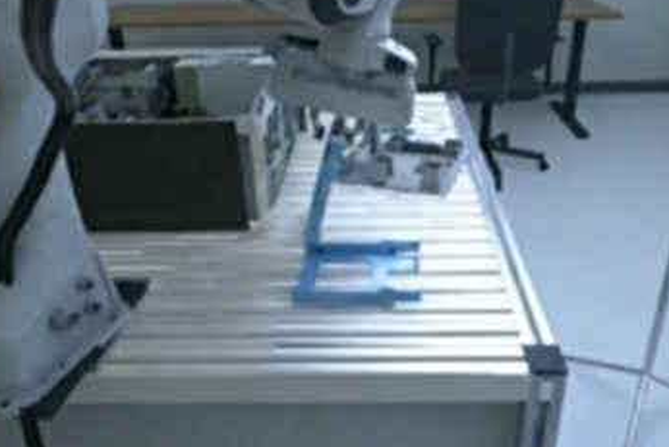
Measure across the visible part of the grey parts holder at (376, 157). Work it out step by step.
Actual span ≈ 20.1 cm
Edges: (350, 151), (459, 172)
Span in pixels = √((459 - 350)² + (172 - 151)²) = 111 px
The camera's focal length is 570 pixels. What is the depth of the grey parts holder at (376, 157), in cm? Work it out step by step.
Distance = focal length × actual span / span in pixels = 570 × 20.1 / 111 = 103.2 cm
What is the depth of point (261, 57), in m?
1.140
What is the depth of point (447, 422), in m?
0.643
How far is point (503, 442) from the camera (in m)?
0.655
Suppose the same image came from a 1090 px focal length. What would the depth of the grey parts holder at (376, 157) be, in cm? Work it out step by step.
Distance = focal length × actual span / span in pixels = 1090 × 20.1 / 111 = 197.4 cm
